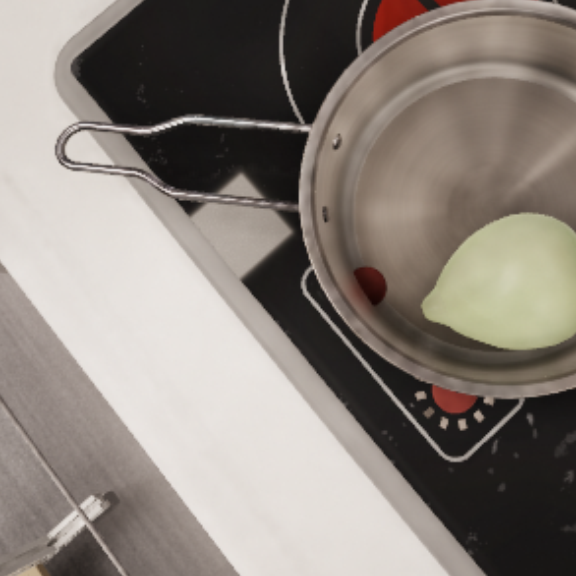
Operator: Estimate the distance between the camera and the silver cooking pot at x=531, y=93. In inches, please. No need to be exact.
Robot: 7
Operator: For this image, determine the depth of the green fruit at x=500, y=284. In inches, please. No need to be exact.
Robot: 6
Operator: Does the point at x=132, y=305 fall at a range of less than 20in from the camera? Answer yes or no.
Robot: Yes
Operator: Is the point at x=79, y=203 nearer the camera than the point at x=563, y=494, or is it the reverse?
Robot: point at x=563, y=494
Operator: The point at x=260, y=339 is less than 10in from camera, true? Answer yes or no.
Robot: Yes
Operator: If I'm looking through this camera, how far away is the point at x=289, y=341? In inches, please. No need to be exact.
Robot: 8
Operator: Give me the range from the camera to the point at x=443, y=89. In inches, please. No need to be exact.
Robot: 7
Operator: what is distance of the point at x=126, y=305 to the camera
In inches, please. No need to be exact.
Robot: 8
